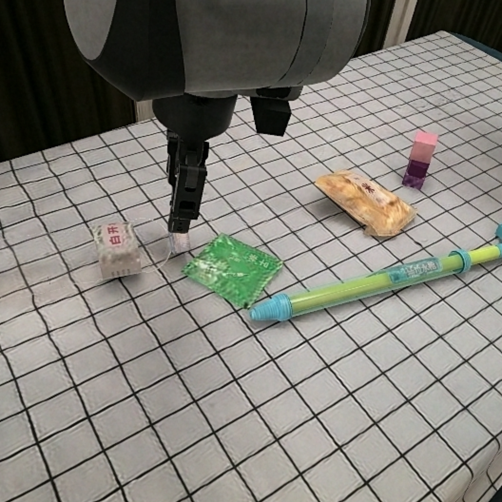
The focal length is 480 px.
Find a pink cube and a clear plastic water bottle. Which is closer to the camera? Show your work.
Pink cube: at (423, 144), depth ≈ 71.5 cm
Clear plastic water bottle: at (126, 240), depth ≈ 54.1 cm
Compare the depths: 54.1 < 71.5
Closer: clear plastic water bottle
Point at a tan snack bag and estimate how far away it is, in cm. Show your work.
Pixel: (395, 211)
Edge pixels: (318, 177), (402, 228)
Size in pixels = √((402 − 318)² + (228 − 177)²) = 98 px
Physical size ≈ 13.9 cm
Distance from the camera = focal length × physical size / size in pixels = 480 × 13.9 / 98 = 68.1 cm
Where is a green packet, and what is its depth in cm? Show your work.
Pixel: (225, 262)
Edge pixels: (203, 249), (265, 286)
Size in pixels = √((265 − 203)² + (286 − 249)²) = 72 px
Physical size ≈ 9.6 cm
Distance from the camera = focal length × physical size / size in pixels = 480 × 9.6 / 72 = 64.0 cm
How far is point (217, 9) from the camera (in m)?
0.234
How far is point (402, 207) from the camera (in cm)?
68.1
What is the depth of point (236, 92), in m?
0.396
